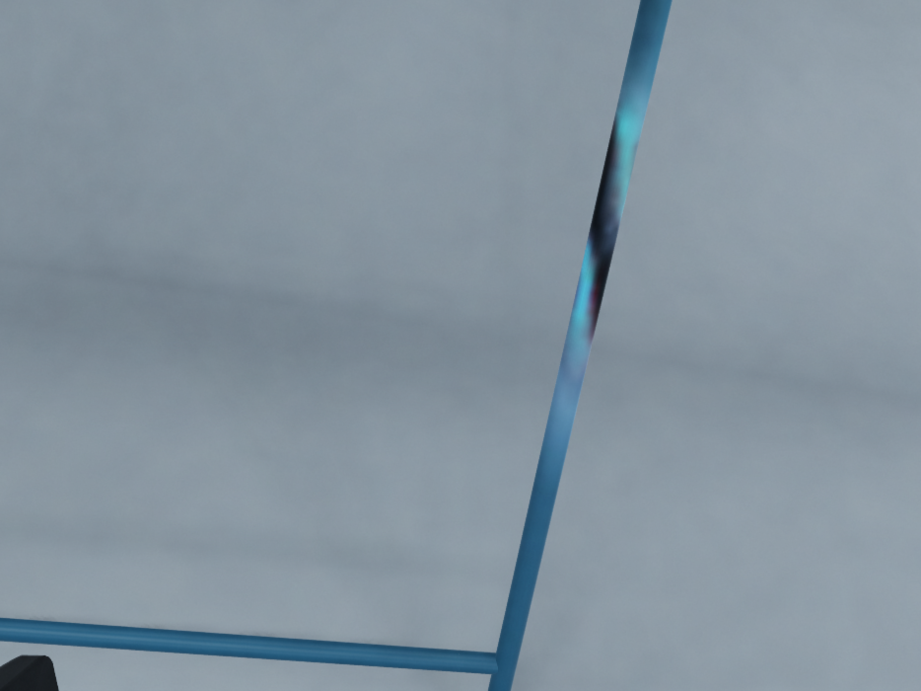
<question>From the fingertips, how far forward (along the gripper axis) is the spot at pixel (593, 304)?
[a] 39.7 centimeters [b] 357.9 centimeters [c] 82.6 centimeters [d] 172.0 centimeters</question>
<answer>a</answer>
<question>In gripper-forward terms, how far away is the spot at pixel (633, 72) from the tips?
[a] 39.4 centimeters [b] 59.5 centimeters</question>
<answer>a</answer>
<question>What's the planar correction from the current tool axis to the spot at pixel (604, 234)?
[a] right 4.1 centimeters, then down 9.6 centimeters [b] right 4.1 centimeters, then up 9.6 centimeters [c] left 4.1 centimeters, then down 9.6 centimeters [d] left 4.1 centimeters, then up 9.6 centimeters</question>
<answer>a</answer>
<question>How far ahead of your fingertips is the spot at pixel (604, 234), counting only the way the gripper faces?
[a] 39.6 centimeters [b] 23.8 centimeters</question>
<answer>a</answer>
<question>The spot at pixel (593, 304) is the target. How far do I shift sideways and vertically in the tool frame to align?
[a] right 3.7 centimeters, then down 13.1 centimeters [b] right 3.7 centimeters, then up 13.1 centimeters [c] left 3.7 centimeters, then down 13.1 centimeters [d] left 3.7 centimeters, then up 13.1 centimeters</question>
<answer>a</answer>
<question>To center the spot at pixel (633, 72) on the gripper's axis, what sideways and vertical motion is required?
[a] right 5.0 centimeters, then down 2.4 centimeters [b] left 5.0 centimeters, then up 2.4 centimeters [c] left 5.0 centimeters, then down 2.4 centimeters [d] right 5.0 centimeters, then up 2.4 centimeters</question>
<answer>a</answer>
